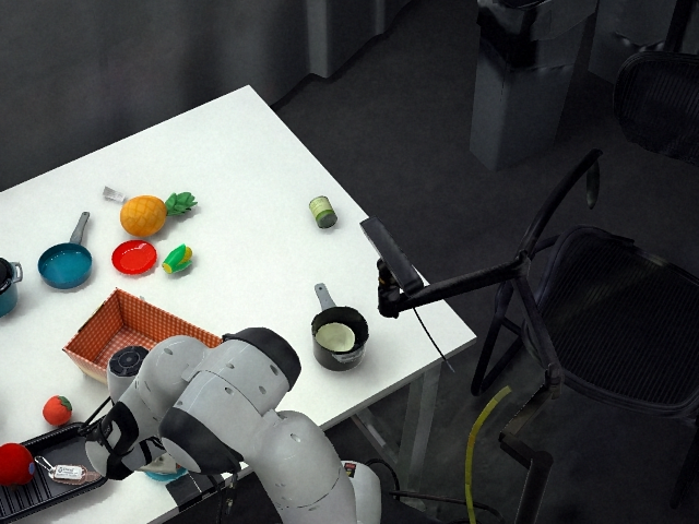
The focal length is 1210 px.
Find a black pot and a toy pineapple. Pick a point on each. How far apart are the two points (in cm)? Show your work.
Black pot: pixel (346, 313), depth ≈ 247.9 cm
Toy pineapple: pixel (135, 223), depth ≈ 262.4 cm
Offset across the image ≈ 49.4 cm
Depth offset = 262.4 - 247.9 = 14.5 cm
Straight-line distance = sqrt(offset across the image^2 + depth offset^2) = sqrt(49.4^2 + 14.5^2) = 51.5 cm
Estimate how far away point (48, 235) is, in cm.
267.4
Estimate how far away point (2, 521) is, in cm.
220.0
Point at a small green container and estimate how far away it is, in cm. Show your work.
Position in the image: (326, 211)
Edge pixels: (315, 197), (330, 226)
Size in pixels = sqrt((330 - 315)^2 + (226 - 197)^2) = 33 px
Actual size ≈ 7.2 cm
Depth = focal length * actual size / size in pixels = 1210 * 7.2 / 33 = 264.0 cm
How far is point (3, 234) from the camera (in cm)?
267.2
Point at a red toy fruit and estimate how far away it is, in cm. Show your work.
Position in the image: (57, 414)
Edge pixels: (49, 423), (66, 398)
Size in pixels = sqrt((66 - 49)^2 + (423 - 398)^2) = 30 px
Actual size ≈ 5.7 cm
Depth = focal length * actual size / size in pixels = 1210 * 5.7 / 30 = 229.9 cm
